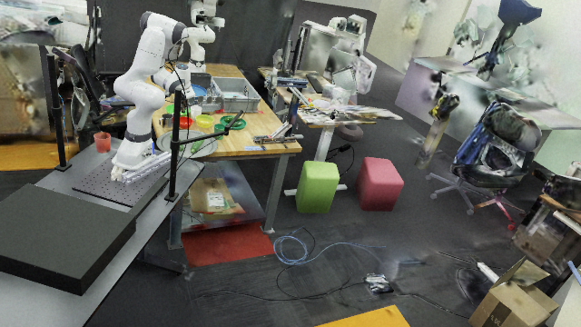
| camera-to-spot at <28, 62> distance | 10 ft |
| nearest pick (the red cup near <103, 136>, the spot at <172, 282>) | The red cup near <103, 136> |
| depth of the spot at <265, 122> | 9 ft |
| closer one (the spot at <108, 134>, the spot at <31, 253>) | The spot at <31, 253> |
| less depth (the spot at <391, 227> vs the spot at <144, 268>) | The spot at <144, 268> |
| the red cup near <103, 136> to the spot at <391, 227> dist | 8 ft |
